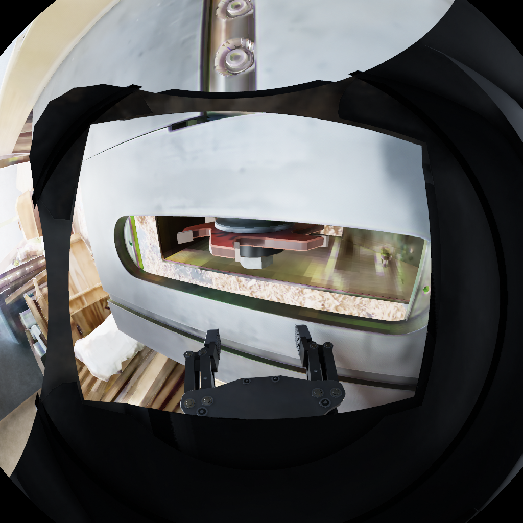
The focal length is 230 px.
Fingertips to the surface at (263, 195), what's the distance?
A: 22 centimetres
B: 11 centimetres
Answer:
B
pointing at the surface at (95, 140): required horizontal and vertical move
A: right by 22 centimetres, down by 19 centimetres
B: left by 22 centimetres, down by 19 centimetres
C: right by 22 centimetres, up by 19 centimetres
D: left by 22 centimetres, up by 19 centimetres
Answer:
D
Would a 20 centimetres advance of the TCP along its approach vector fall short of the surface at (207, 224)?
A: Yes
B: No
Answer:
B
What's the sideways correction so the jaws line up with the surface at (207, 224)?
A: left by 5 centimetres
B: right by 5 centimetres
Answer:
A
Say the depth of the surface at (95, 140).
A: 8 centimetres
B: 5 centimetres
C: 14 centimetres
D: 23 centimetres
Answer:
D
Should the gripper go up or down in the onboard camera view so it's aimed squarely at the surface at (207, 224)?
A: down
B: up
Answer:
B
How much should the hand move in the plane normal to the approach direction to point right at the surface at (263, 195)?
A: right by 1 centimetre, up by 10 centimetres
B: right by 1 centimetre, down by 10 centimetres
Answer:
A
